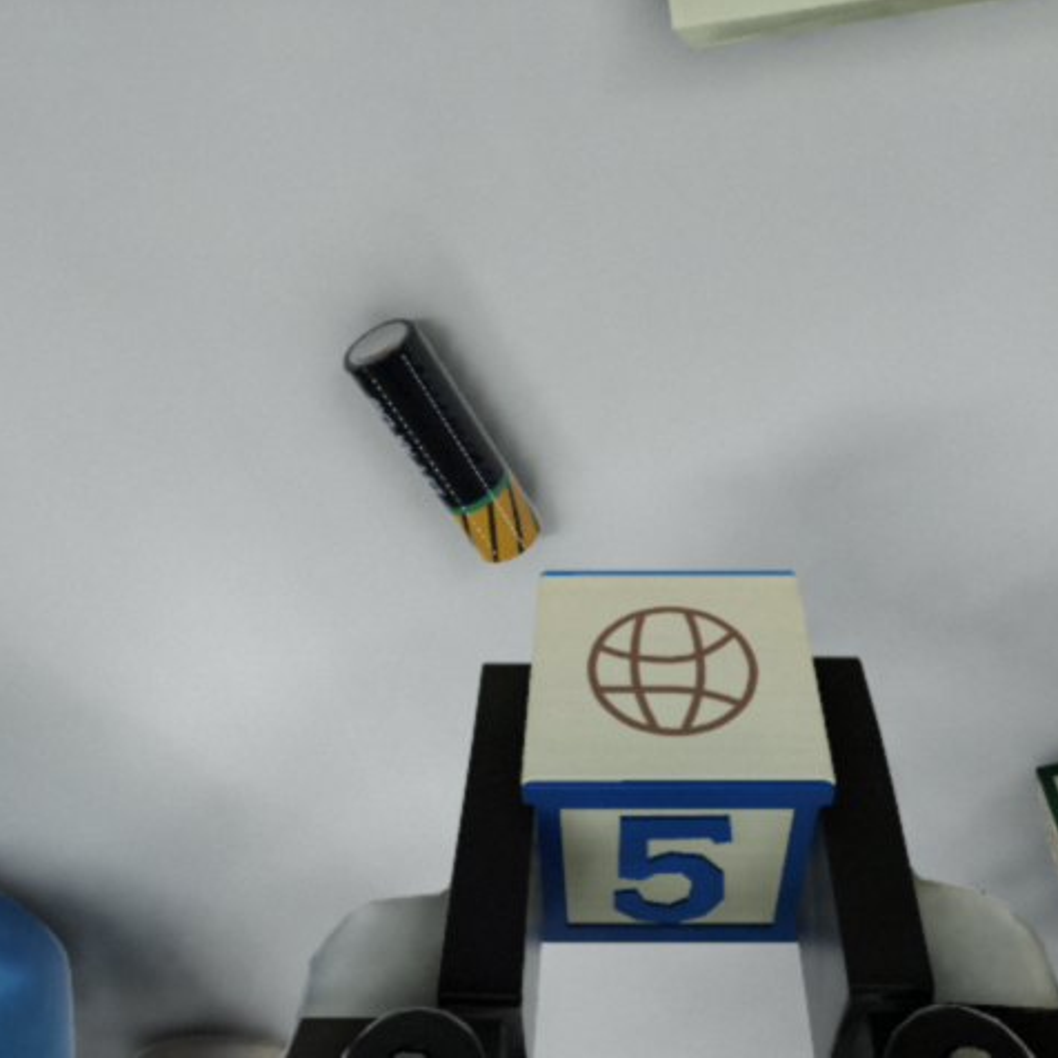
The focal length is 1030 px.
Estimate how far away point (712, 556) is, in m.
0.22
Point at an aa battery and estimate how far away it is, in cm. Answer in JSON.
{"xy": [401, 372], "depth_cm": 17.3}
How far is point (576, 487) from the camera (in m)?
0.21
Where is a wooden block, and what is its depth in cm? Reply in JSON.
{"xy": [636, 830], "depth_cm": 10.0}
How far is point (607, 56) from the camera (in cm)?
15.3
